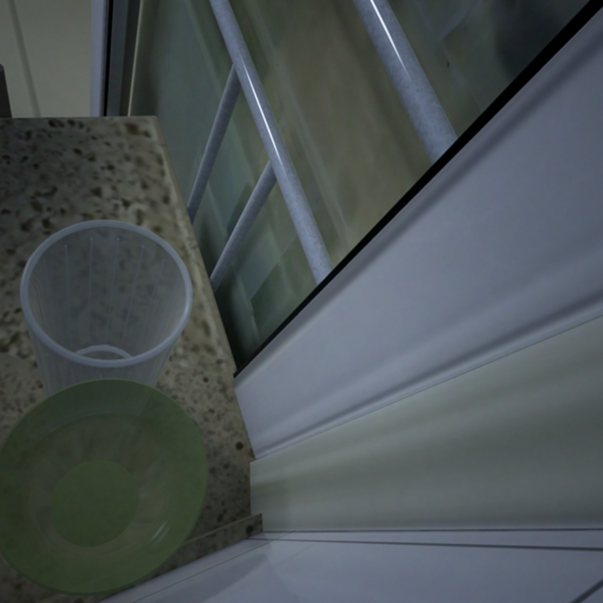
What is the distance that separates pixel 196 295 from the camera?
1.831 feet

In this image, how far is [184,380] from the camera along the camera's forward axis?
515 mm

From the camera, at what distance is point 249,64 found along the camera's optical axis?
42.1cm

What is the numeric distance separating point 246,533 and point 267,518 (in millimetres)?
25

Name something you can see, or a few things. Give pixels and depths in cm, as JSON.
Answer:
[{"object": "round clear vase", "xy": [113, 318], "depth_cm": 42.1}]

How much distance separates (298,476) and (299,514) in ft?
0.089

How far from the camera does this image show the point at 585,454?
164mm

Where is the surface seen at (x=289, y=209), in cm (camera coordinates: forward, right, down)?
(38.8, -1.0, -7.2)

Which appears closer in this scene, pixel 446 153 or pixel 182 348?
pixel 446 153

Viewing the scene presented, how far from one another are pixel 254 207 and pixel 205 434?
232mm

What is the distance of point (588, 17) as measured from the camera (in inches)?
6.32

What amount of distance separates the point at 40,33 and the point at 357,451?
73.41 inches

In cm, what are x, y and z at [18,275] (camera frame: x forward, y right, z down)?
(49.5, -28.3, -2.6)

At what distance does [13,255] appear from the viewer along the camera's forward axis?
0.501 meters

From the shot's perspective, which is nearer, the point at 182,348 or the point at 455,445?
the point at 455,445

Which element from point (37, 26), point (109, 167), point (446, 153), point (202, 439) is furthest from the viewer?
point (37, 26)

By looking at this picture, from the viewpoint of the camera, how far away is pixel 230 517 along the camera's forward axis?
47.9 centimetres

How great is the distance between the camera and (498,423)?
0.658 feet
